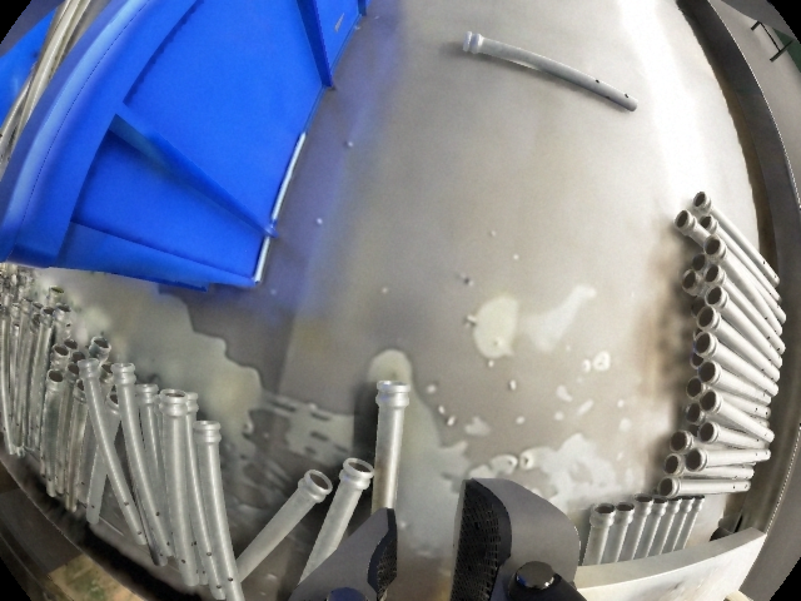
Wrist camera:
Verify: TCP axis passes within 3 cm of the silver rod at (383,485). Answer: Yes.
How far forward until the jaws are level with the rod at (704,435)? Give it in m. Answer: About 0.033 m.
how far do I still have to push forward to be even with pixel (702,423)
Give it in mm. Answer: About 34 mm.
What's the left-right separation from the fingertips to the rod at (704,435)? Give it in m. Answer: Right by 0.184 m.
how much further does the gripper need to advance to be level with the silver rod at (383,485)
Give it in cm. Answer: About 3.3 cm.
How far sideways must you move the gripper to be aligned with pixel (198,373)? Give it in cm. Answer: Left by 11.6 cm.
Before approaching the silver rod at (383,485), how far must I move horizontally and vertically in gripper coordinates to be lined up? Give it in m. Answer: Left by 0.016 m and down by 0.010 m.
